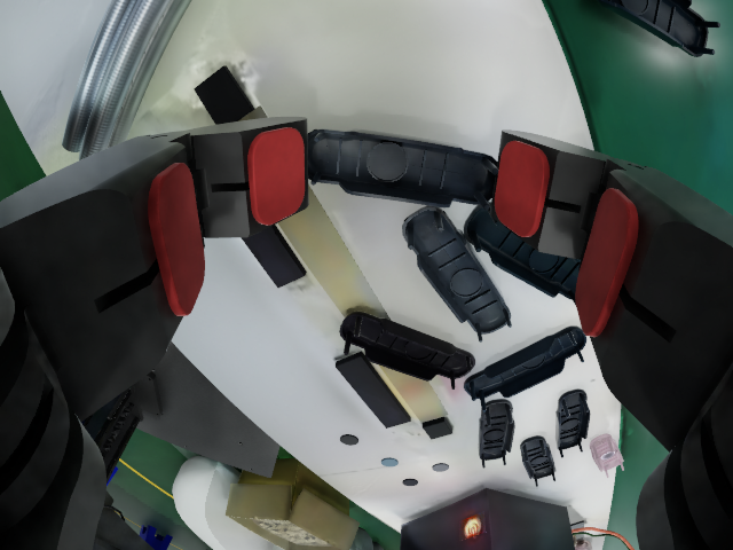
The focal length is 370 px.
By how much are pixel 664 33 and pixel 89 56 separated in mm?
269

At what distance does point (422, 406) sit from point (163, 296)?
0.762 ft

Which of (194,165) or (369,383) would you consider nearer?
(194,165)

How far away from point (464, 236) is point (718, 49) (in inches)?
7.63

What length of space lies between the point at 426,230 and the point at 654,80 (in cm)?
15.1

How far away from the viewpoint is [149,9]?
110 mm

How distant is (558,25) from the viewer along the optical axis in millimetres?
127

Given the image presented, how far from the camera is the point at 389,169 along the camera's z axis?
0.530ft

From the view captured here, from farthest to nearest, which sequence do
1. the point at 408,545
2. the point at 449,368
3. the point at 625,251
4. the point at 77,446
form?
the point at 408,545
the point at 449,368
the point at 625,251
the point at 77,446

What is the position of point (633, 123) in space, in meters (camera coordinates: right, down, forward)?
(0.139, -0.079, 0.145)

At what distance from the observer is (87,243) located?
0.051 meters

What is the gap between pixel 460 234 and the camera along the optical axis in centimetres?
17.6

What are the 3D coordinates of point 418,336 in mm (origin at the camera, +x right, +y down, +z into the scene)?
(31, 36, 215)

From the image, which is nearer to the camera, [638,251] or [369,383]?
[638,251]

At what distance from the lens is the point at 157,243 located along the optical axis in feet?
0.219

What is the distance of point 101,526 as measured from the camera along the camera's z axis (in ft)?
1.358

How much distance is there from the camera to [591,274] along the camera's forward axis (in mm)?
82
